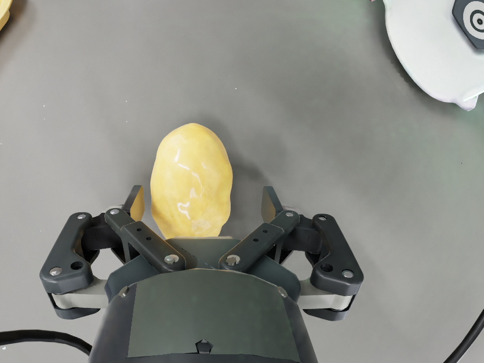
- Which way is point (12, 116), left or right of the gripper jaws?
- left
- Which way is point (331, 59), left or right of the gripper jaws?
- right
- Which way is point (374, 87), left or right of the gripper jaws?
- right
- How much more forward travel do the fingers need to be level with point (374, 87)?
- 3.1 in
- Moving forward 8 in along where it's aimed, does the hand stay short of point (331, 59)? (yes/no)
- no
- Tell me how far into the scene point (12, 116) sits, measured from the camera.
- 10.0 in
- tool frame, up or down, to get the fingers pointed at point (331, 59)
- up
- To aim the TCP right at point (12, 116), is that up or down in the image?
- up
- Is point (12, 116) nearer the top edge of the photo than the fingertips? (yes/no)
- yes
